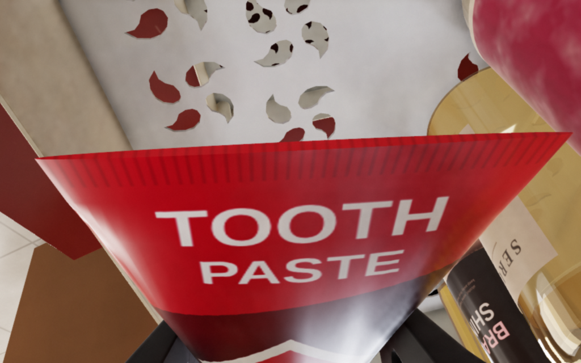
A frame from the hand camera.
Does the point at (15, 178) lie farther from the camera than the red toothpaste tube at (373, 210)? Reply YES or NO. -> YES
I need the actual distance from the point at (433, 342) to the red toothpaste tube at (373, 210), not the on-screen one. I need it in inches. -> ~1.6 inches
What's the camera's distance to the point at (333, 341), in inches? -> ~3.0 inches
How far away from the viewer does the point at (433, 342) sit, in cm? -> ~8.0 centimetres
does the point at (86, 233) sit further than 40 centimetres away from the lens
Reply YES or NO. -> YES
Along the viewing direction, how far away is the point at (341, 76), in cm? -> ~15.3 centimetres
